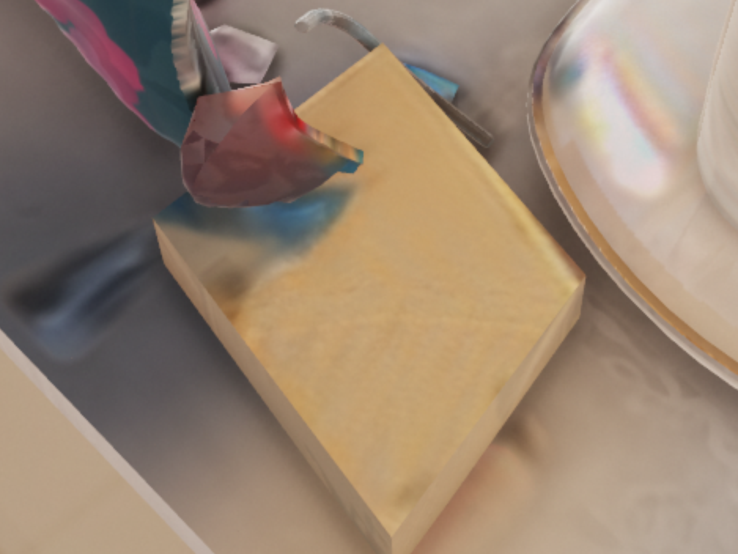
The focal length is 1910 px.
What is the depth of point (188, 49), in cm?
56.8
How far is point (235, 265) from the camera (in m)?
0.568
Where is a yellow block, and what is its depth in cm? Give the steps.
Location: (323, 304)
Edges: (265, 402), (525, 204)
Span in the image = sqrt((525 - 265)^2 + (402 - 204)^2) = 327 px
Actual span: about 9.9 cm
Distance from the camera = focal length * actual span / span in the image = 1910 * 9.9 / 327 = 57.8 cm
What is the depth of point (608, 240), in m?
0.586
